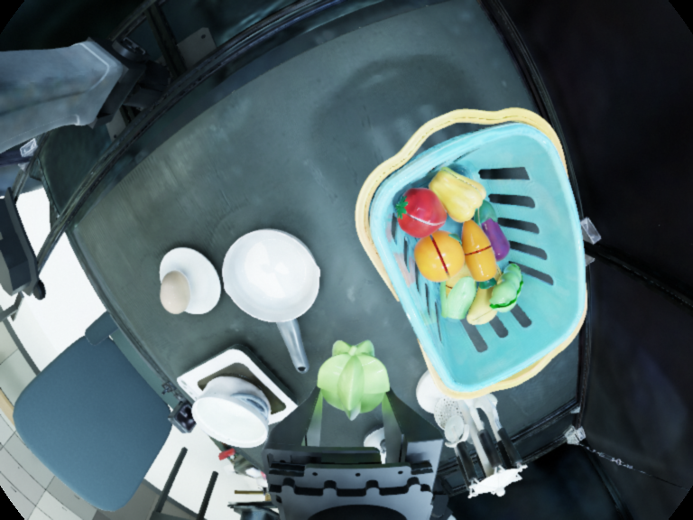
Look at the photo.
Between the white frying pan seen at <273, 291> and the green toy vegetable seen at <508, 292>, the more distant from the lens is the white frying pan.
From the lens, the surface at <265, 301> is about 36.2 cm away.
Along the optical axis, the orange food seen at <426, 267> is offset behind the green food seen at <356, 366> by 12.9 cm.
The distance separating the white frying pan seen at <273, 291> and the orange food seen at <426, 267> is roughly 19.3 cm.
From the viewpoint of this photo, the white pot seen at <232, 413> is 39.7 cm away.
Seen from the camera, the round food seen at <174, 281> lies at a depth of 32.0 cm.
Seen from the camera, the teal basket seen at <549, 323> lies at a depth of 26.3 cm.
